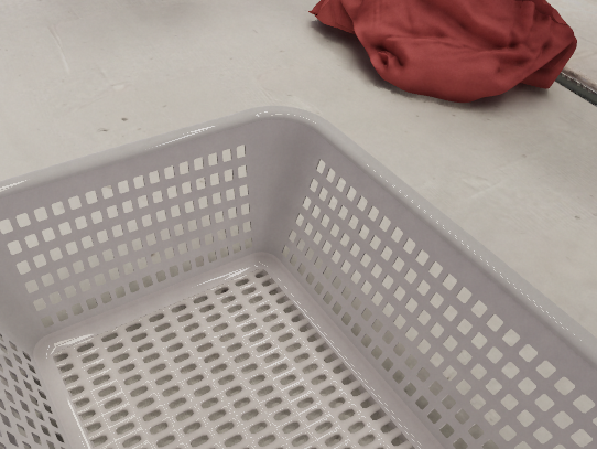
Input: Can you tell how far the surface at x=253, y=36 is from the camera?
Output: 70.5 centimeters.
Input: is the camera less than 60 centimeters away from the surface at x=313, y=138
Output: Yes.
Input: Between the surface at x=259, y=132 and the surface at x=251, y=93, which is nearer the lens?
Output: The surface at x=259, y=132.
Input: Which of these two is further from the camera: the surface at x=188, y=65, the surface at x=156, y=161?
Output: The surface at x=188, y=65.
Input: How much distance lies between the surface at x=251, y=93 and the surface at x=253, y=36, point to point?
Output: 13.9 centimeters.
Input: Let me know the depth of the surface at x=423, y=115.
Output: 60.3 centimeters.
